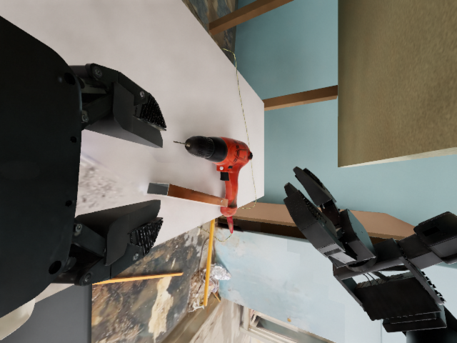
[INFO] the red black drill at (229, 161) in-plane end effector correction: 6 cm right, 3 cm up.
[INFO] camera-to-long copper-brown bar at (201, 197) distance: 32 cm.
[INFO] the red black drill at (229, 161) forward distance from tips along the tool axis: 22 cm.
